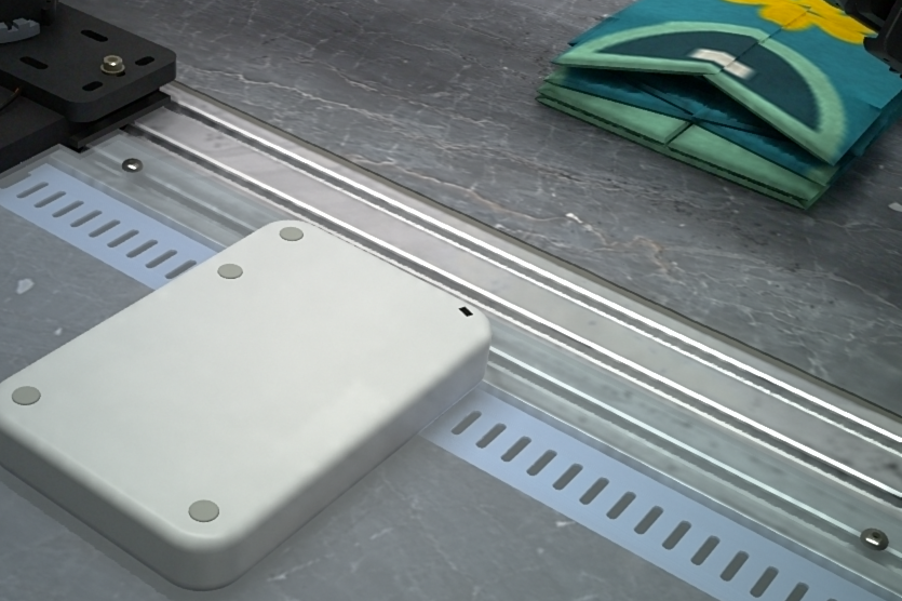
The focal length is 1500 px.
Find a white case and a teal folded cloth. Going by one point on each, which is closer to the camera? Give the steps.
White case: at (200, 361), depth: about 52.5 cm
Teal folded cloth: at (664, 63), depth: about 72.5 cm
Depths: 52.5 < 72.5
Closer: white case
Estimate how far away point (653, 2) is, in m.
0.80
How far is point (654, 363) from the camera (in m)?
0.59
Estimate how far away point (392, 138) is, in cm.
71.6
